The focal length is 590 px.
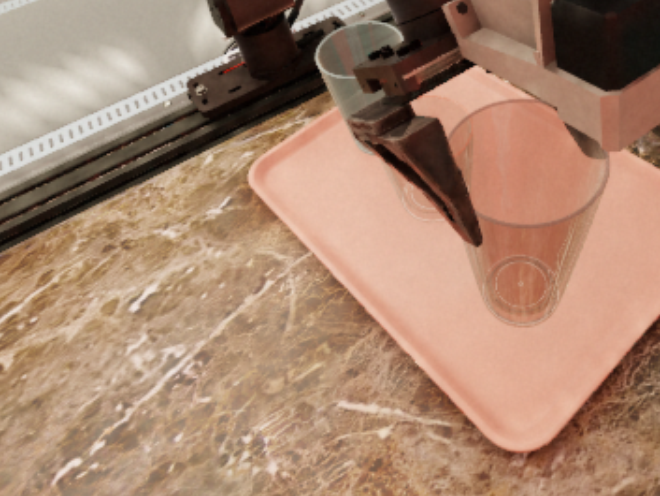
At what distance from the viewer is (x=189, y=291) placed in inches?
21.91

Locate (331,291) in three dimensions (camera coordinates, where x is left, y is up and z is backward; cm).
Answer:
(-0.6, -3.2, -51.5)

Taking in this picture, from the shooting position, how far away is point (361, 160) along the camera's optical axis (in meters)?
0.585

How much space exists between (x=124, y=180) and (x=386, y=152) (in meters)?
0.461

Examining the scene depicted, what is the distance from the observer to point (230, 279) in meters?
0.551

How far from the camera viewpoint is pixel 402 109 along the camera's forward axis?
0.246 metres

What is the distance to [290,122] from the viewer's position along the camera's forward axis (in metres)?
0.648

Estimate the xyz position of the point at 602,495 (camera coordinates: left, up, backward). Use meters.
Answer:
(-0.174, -0.152, -0.377)

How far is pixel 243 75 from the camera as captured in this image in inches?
26.88

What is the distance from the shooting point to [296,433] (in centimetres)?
45.9

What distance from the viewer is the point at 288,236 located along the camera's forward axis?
0.560 metres

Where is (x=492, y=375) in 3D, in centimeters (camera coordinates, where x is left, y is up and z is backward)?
(-12.1, -8.9, -43.4)

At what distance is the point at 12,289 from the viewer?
61.4 centimetres

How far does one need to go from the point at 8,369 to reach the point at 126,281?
0.105 m

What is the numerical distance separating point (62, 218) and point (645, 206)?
575 millimetres
